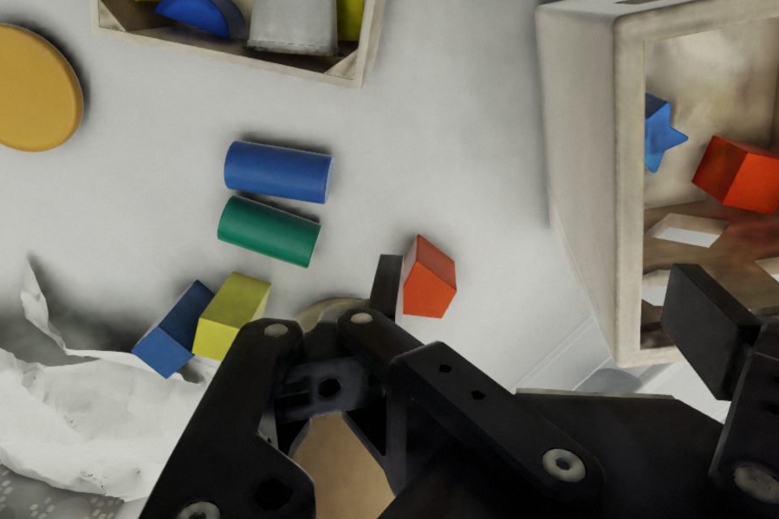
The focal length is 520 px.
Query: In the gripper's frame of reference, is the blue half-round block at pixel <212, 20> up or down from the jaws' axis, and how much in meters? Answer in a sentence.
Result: Seen from the wrist camera, the blue half-round block at pixel <212, 20> sits off the gripper axis vertically, at 0.08 m up.
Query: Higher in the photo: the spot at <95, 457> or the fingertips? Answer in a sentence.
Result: The fingertips are higher in the photo.
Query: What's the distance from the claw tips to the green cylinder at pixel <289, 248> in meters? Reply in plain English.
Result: Straight-line range from the fingertips to the green cylinder at pixel <289, 248>: 0.19 m.
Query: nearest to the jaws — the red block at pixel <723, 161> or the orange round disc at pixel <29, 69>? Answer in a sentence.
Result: Between the red block at pixel <723, 161> and the orange round disc at pixel <29, 69>, my fingertips are closest to the red block.
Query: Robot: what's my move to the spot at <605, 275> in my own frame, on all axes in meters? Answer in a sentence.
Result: The TCP reaches the spot at <605, 275> after a tool-frame translation of 0.04 m to the right, 0.02 m down and 0.04 m forward.
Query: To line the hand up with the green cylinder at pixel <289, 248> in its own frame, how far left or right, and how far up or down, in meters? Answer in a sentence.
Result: To center the green cylinder at pixel <289, 248> on the tool axis, the gripper moves 0.12 m to the left and 0.05 m down.
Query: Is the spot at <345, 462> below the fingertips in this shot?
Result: Yes.
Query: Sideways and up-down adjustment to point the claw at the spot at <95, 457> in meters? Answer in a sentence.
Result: The lateral and vertical move bringing the gripper in line with the spot at <95, 457> is 0.27 m to the left and 0.21 m down.
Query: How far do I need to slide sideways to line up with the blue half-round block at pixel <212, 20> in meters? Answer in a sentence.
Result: I need to move sideways to line up with the blue half-round block at pixel <212, 20>, and the move is 0.15 m to the left.
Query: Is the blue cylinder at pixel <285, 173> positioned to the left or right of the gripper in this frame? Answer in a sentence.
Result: To center on the blue cylinder at pixel <285, 173>, the arm must translate left.
